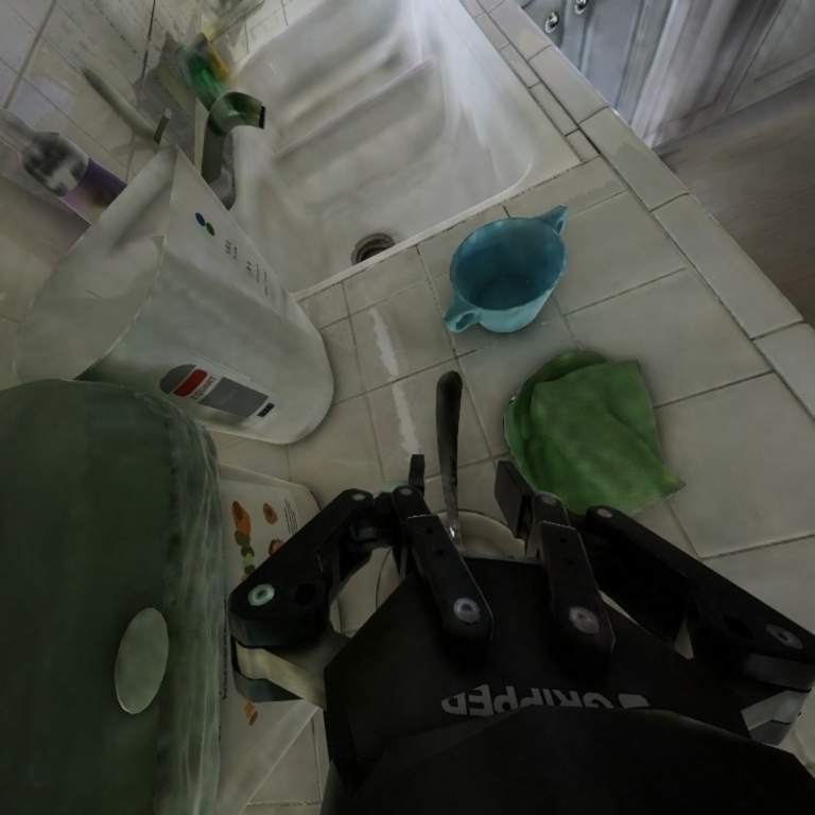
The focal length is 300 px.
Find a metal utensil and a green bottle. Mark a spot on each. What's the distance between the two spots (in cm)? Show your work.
Metal utensil: at (447, 418), depth ≈ 21.6 cm
Green bottle: at (204, 89), depth ≈ 64.6 cm
Difference in the image plane ≈ 82.3 cm
Depth difference = 64.6 − 21.6 = 43.0 cm
Straight-line distance = √(difference in the image plane² + depth difference²) = √(82.3² + 43.0²) = 92.9 cm
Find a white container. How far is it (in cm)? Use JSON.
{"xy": [125, 288], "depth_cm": 25.6}
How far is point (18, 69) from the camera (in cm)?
36.1
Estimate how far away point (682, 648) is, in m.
0.078
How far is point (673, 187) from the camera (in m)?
0.300
